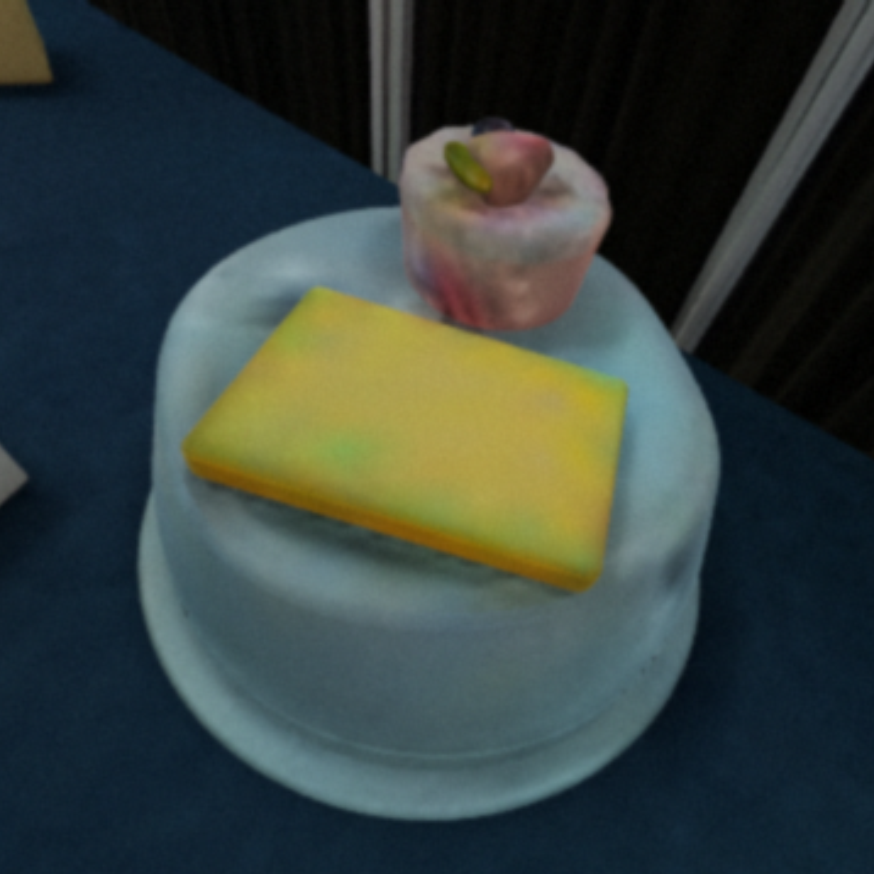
The round toy cake at 499,206 has a width of 6.4 cm.
The round toy cake at 499,206 and the yellow sponge block at 445,452 are 7.7 cm apart.
In the real world, the longest dimension of the yellow sponge block at 445,452 is about 10.3 cm.
